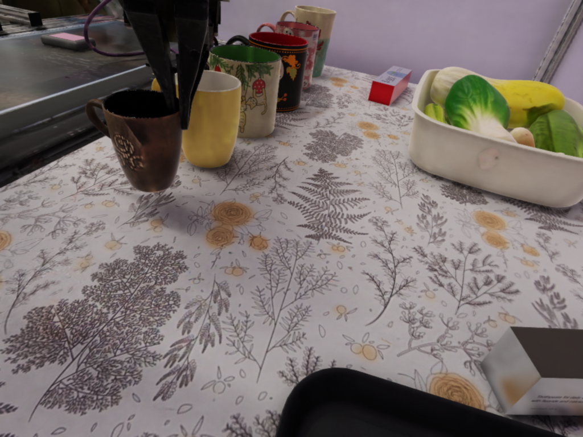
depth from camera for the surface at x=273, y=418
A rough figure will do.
Estimated at 0.23 m.

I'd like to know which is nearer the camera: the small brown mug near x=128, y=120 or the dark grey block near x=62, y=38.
It's the small brown mug.

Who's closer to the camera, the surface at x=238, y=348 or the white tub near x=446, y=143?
The surface at x=238, y=348 is nearer.

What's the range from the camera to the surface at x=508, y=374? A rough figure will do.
The depth is 0.24 m.

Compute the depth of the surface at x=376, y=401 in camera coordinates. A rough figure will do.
Somewhere near 0.23 m.

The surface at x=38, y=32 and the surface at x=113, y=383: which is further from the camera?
the surface at x=38, y=32

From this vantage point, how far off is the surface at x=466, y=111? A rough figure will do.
Depth: 0.56 m.

